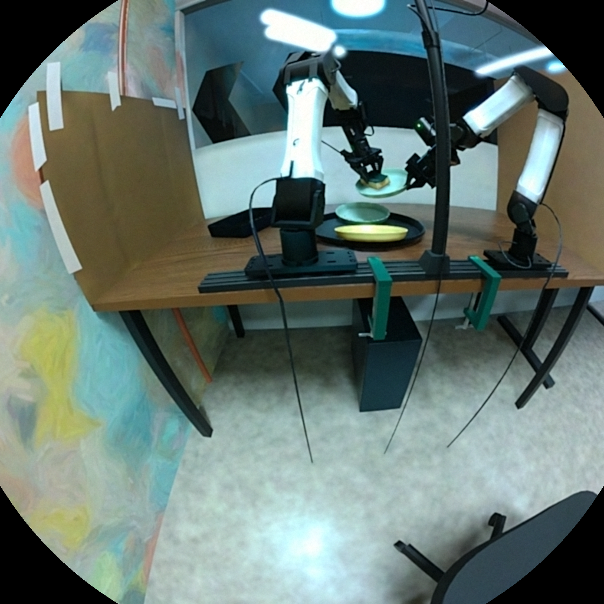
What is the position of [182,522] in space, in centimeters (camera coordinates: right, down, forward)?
(-44.7, 82.4, 56.5)

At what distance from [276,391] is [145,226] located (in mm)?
913

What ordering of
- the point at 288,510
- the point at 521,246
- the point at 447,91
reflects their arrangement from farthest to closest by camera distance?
the point at 447,91
the point at 288,510
the point at 521,246

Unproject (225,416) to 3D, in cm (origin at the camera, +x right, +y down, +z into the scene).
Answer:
(-35.4, 52.9, 100.6)

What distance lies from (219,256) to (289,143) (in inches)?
14.36

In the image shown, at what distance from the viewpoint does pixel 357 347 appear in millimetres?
1012

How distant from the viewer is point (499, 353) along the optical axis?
1.086 metres

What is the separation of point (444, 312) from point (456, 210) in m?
0.720

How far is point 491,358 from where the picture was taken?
107.1 centimetres

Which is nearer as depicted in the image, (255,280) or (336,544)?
(255,280)

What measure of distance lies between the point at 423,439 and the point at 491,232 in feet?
2.764

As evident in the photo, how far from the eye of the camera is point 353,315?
3.782 feet

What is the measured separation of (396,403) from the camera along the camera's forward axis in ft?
3.038

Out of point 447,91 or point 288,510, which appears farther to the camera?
point 447,91

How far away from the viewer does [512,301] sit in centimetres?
132.0

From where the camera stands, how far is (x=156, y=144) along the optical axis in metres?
0.693

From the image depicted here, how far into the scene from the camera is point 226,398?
1094 millimetres
